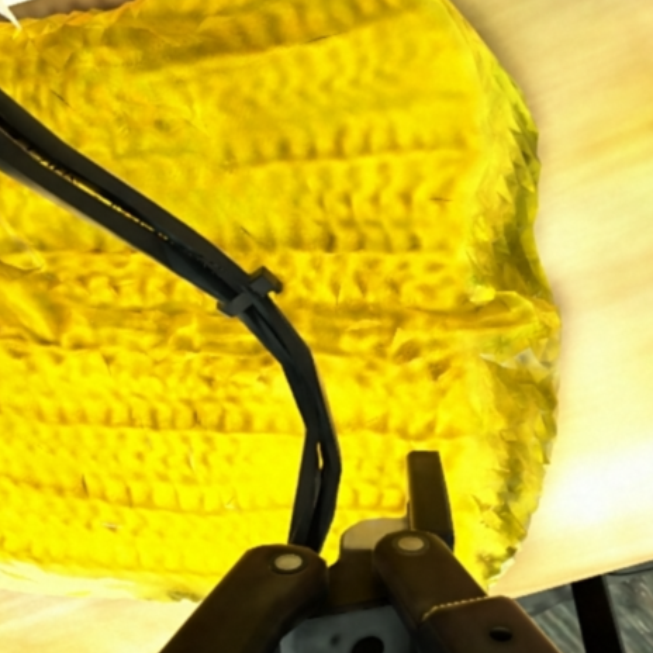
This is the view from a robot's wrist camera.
<question>Between pixel x=362, y=344 and pixel x=591, y=593, what's the distance?
(A) 49.6cm (B) 106.9cm</question>
<answer>(B)</answer>
<question>How far from the camera would you say pixel x=552, y=524 is?
(A) 14.5cm (B) 23.5cm</question>
<answer>(B)</answer>
<question>closer to camera: pixel x=591, y=593 or pixel x=180, y=404?
(A) pixel x=180, y=404 (B) pixel x=591, y=593</question>
<answer>(A)</answer>
<question>Say how far pixel x=596, y=558 is from pixel x=552, y=524.
(A) 2.1cm (B) 1.0cm (C) 0.5cm</question>
<answer>(A)</answer>
